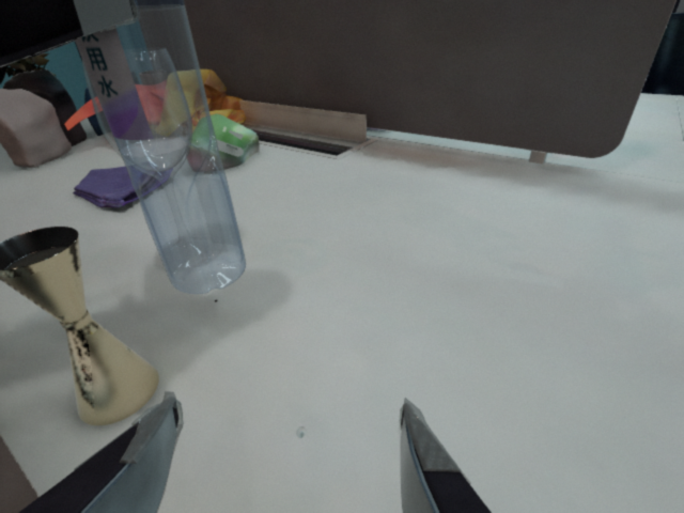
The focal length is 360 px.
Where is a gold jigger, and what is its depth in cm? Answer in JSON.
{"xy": [97, 366], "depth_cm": 22.7}
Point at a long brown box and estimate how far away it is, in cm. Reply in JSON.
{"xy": [342, 122], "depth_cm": 75.0}
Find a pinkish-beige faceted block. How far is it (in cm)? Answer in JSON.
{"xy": [40, 135], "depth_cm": 68.9}
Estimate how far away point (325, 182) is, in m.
0.57
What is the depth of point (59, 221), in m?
0.49
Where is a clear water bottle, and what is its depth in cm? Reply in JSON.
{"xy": [152, 55], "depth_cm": 19.4}
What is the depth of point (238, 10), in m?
0.81
